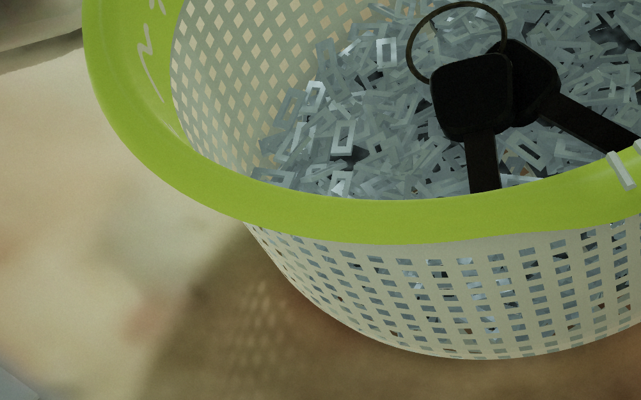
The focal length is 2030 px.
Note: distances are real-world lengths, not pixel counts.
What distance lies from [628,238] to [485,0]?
112mm

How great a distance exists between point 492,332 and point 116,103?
8.9cm

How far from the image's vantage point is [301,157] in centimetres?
45.6

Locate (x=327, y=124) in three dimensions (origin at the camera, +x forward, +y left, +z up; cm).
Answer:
(46.0, -0.2, 1.7)

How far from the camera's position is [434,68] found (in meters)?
0.462

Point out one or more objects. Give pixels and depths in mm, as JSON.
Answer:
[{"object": "black keys", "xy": [485, 94], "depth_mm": 442}, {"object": "green rimmed sieve basket", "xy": [504, 220], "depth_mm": 349}]

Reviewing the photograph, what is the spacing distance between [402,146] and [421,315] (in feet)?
0.201

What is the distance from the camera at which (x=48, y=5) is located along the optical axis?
0.519m

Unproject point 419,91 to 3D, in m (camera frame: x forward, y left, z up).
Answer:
(0.462, -0.023, 0.025)

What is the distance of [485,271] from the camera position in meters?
0.380

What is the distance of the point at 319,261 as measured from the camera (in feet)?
1.293

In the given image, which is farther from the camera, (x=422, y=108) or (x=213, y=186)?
(x=422, y=108)

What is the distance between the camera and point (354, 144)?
45.5cm

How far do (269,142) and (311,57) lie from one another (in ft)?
0.087

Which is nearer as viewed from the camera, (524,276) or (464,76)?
(524,276)

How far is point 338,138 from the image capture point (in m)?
0.456

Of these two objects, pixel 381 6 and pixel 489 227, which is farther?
pixel 381 6

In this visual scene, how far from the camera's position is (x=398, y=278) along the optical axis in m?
0.386
